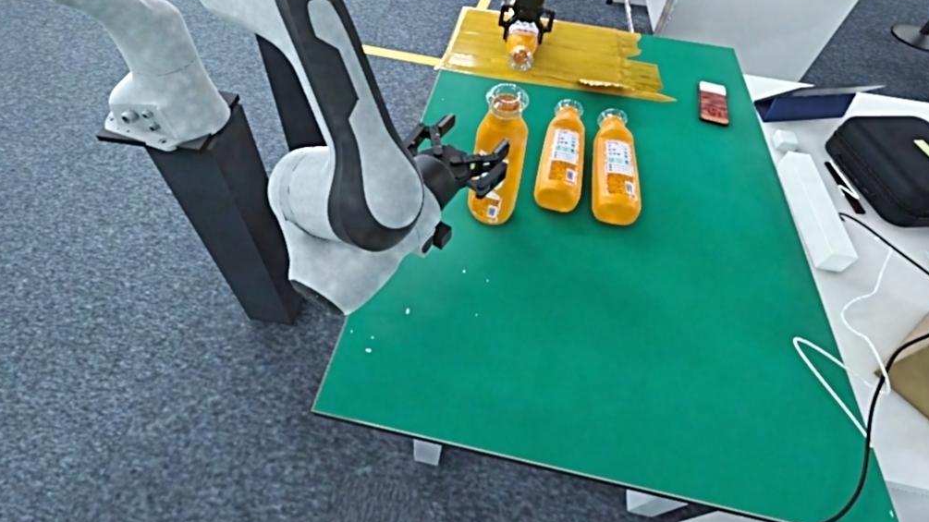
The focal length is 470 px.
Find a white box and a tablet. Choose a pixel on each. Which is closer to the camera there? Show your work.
White box: at (804, 179), depth ~ 97.0 cm
Tablet: at (799, 107), depth ~ 115.2 cm
Depths: 97.0 < 115.2
Closer: white box
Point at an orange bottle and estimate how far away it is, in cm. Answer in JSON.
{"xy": [561, 168], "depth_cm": 92.0}
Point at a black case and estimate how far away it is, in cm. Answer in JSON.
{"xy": [925, 174], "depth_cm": 93.4}
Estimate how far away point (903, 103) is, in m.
1.248
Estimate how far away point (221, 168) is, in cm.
94.7
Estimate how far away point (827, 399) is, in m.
0.723
